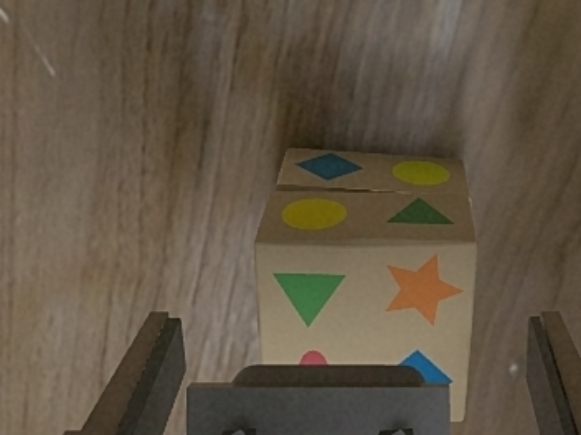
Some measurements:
[INFO] camera range gap point 2,295 over point 122,429: 10.2 cm
[INFO] estimated 3D distance, point 40,155 to point 122,429: 10.5 cm
[INFO] range to point 63,144: 23.5 cm
[INFO] estimated depth of point 40,155: 23.7 cm
[INFO] deeper of point 492,132 and point 190,308: Point 190,308
[INFO] point 444,129 depth: 22.1 cm
